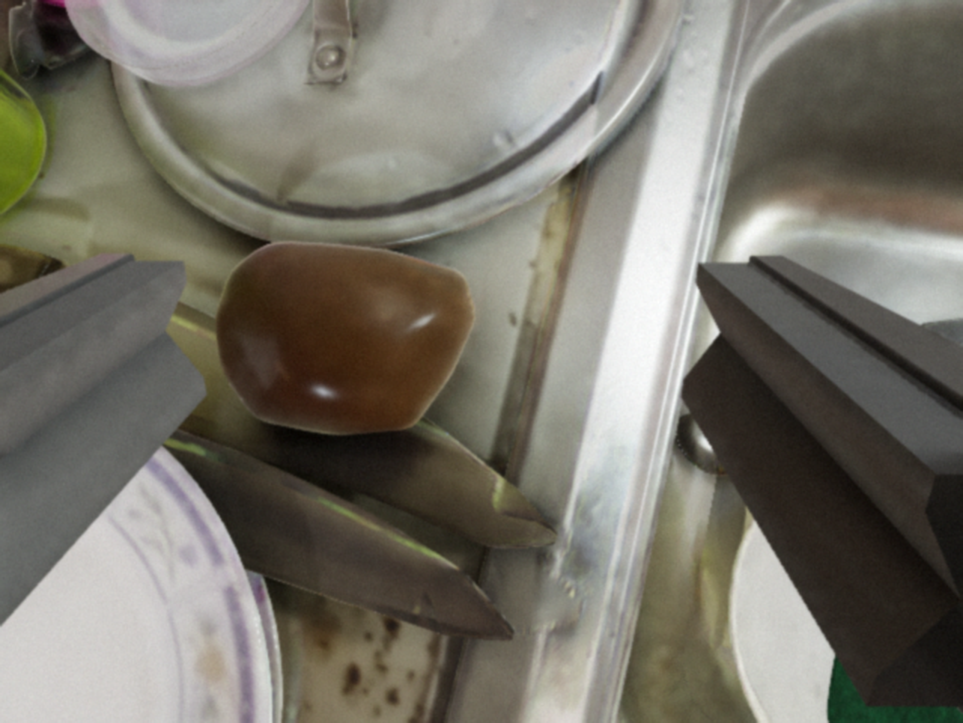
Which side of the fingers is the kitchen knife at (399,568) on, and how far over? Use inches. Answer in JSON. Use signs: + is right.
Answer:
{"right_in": -0.8}
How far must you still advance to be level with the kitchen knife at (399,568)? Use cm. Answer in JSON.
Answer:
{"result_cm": 5.8}
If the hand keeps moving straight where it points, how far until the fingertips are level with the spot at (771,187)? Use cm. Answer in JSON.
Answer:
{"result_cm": 29.9}
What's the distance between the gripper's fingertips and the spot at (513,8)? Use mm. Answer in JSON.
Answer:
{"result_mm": 185}
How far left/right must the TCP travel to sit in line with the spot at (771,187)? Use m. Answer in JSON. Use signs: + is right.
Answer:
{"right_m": 0.171}
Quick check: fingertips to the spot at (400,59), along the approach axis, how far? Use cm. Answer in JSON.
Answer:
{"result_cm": 17.1}
